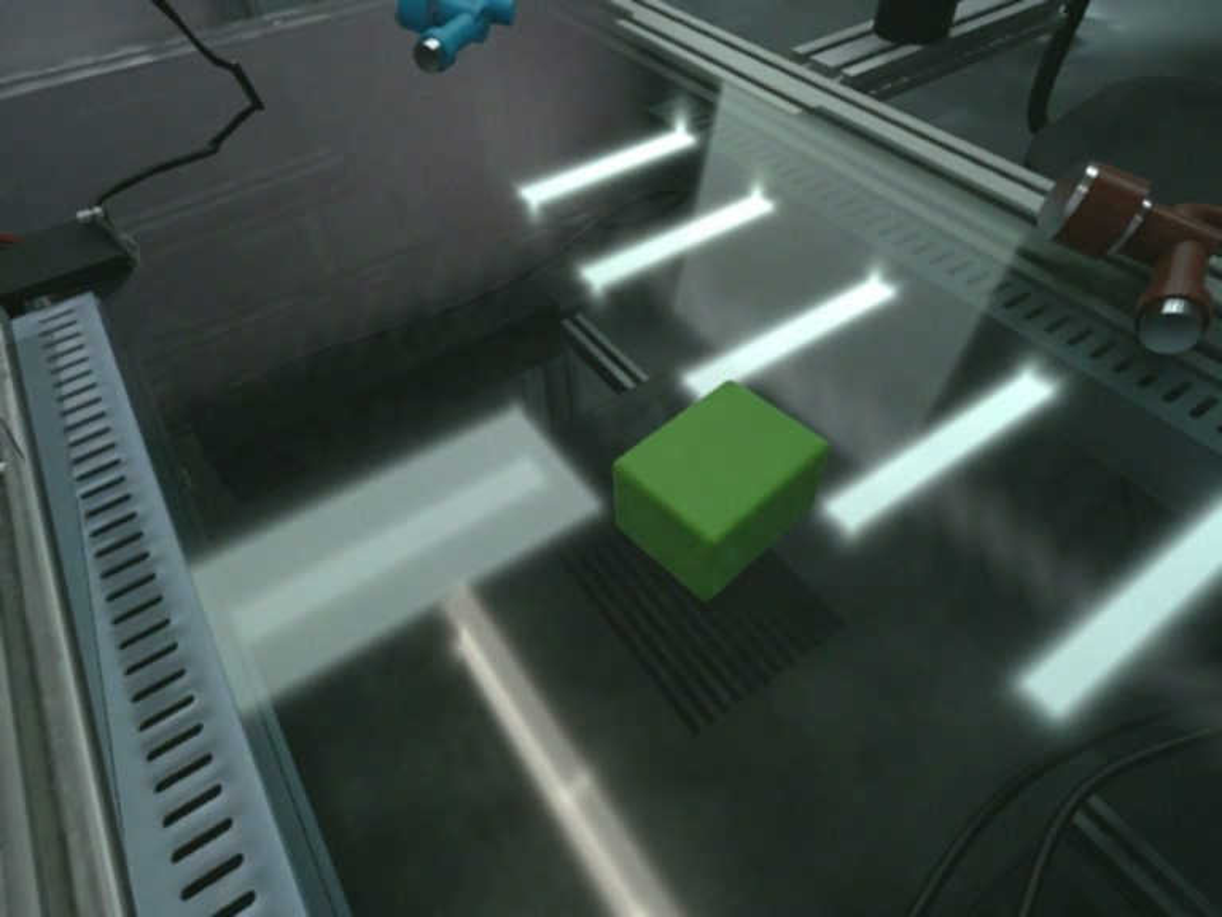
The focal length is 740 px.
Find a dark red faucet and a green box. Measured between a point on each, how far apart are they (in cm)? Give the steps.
Dark red faucet: pixel (1159, 241), depth ~ 32.9 cm
Green box: pixel (713, 492), depth ~ 22.7 cm
Difference across the image ~ 23.9 cm
Depth difference = 32.9 - 22.7 = 10.2 cm
Total distance = sqrt(difference across the image**2 + depth difference**2) = sqrt(23.9**2 + 10.2**2) = 26.0 cm
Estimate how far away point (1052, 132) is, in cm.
100.8
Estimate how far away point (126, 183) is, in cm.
42.1
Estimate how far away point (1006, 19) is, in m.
0.568
